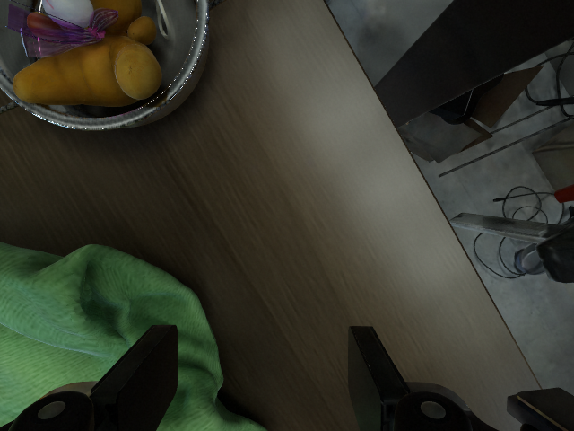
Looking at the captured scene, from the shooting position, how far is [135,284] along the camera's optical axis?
6.02 inches

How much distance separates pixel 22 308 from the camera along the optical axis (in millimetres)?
136

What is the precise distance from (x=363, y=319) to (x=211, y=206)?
0.10 metres

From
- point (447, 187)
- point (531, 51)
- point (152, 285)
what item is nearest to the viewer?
point (152, 285)

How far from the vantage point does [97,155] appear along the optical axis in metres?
0.18

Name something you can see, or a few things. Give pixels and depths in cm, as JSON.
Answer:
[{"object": "orange plush toy", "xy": [91, 74], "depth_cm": 14.1}]

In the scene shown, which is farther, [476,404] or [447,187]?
[447,187]

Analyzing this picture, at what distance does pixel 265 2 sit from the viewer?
0.17 m

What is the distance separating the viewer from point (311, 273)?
0.601 ft

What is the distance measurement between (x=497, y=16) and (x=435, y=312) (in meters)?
0.23

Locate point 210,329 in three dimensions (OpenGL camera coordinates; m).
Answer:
(-0.041, -0.061, -0.183)

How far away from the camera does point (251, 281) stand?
0.601ft

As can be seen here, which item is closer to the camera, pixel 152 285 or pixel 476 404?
pixel 152 285

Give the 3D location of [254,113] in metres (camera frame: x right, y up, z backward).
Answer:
(-0.017, 0.052, -0.175)

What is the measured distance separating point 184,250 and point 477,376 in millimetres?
176

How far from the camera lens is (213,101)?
174 mm

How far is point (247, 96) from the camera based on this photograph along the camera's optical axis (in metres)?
0.17

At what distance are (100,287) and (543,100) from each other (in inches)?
42.13
